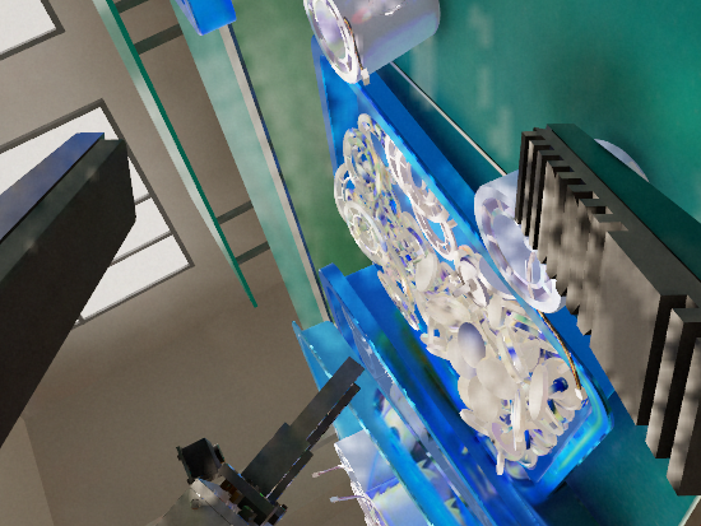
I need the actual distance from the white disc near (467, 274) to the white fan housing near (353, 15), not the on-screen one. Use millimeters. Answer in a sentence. The straight-line distance between the white disc near (467, 274) and the white fan housing near (353, 15) is 187 millimeters.
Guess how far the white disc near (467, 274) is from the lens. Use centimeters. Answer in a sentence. The white disc near (467, 274) appears at a camera distance of 47.9 centimeters.
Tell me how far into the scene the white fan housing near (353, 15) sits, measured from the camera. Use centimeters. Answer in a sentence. The distance from the camera to the white fan housing near (353, 15) is 36.1 centimeters.
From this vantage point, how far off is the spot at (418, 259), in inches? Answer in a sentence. In this image, the depth of the spot at (418, 259) is roughly 23.4 inches.
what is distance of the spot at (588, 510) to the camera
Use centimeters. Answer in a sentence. Relative to the camera, the spot at (588, 510) sits at a depth of 57.8 centimeters.
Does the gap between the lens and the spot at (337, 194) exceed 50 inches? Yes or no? No.
